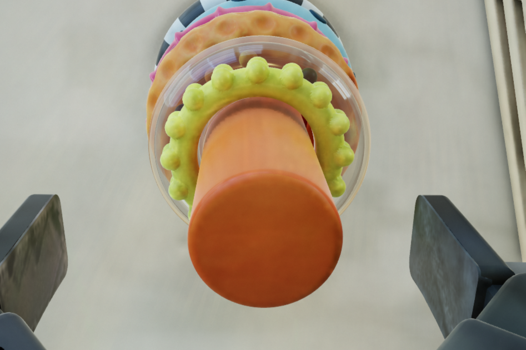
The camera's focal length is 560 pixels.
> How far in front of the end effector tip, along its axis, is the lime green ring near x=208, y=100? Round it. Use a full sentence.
Moving straight along its axis, the tool tip reaches the level of the lime green ring near x=208, y=100 after 2 inches.
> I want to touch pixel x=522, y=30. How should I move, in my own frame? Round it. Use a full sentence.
The three-part move needed to put the fingertips on pixel x=522, y=30 is 5 inches to the right, 1 inch up and 6 inches forward.
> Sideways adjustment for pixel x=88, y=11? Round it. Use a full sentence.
For the fingers to line up with pixel x=88, y=11, the hand should shift 3 inches to the left.
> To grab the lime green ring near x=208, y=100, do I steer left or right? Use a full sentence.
The lime green ring near x=208, y=100 is positioned to the gripper's left.
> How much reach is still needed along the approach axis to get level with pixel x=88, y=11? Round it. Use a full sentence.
The forward offset of pixel x=88, y=11 from the gripper's fingertips along the gripper's axis is 7 inches.
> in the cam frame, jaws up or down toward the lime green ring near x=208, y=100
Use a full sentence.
Judging by the wrist camera, the tool tip reaches alignment with the lime green ring near x=208, y=100 by moving up.
